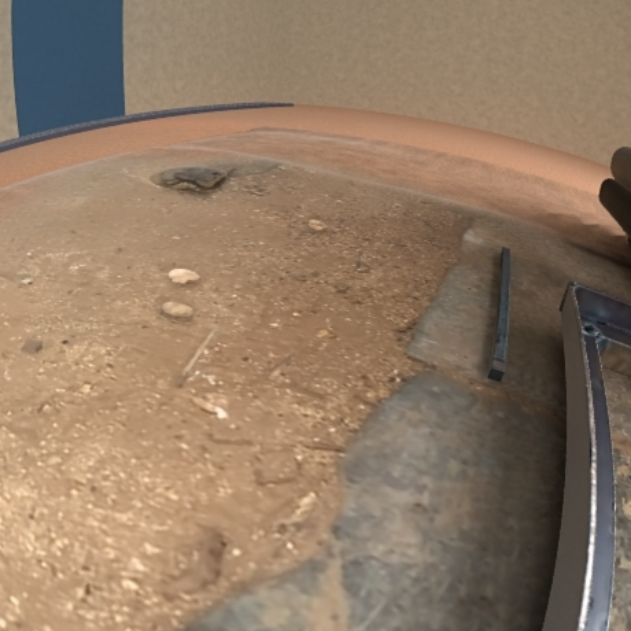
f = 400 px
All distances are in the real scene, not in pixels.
How far does the point at x=589, y=421 sit from the point at x=590, y=546?
roughly 8.0 cm
Distance of the point at x=622, y=366 from the lens?
roughly 30.0 cm
Are the camera and the point at x=596, y=554 more than 30 cm apart?
no
What's the z-distance of the point at x=589, y=441 from the camera?
roughly 16.9 cm
How far into the scene is the point at x=596, y=414, counting from the camera?
roughly 22.0 cm
Judging by depth only, is the point at x=591, y=628 nearer to the viewer than the point at x=589, y=421?
yes
Guess how far the point at x=590, y=546 is from the lens.
roughly 11.8 cm
